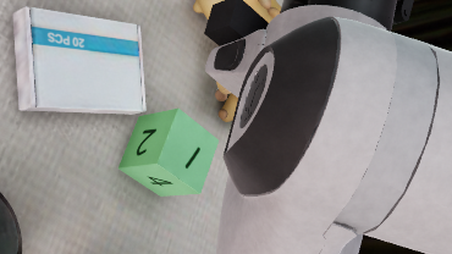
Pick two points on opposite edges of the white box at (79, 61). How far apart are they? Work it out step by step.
Real span ≈ 9.4 cm
Edge pixels: (77, 112), (81, 15)
Span in the image = √((81 - 77)² + (112 - 15)²) = 97 px
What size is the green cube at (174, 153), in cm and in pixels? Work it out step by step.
Real span ≈ 9.1 cm
Edge pixels: (130, 136), (209, 168)
Span in the image = √((209 - 130)² + (168 - 136)²) = 85 px
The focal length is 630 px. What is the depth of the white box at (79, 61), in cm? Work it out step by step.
Depth = focal length · real span / span in the image = 630 · 9.4 / 97 = 61.1 cm
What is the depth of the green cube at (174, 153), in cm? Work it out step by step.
Depth = focal length · real span / span in the image = 630 · 9.1 / 85 = 67.4 cm
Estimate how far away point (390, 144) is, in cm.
25.6
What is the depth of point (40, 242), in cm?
59.5
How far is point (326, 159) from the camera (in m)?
0.259
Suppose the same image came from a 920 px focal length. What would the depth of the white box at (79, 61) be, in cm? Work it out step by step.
Depth = focal length · real span / span in the image = 920 · 9.4 / 97 = 89.2 cm
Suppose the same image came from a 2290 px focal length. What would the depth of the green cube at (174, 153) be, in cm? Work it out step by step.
Depth = focal length · real span / span in the image = 2290 · 9.1 / 85 = 245.2 cm
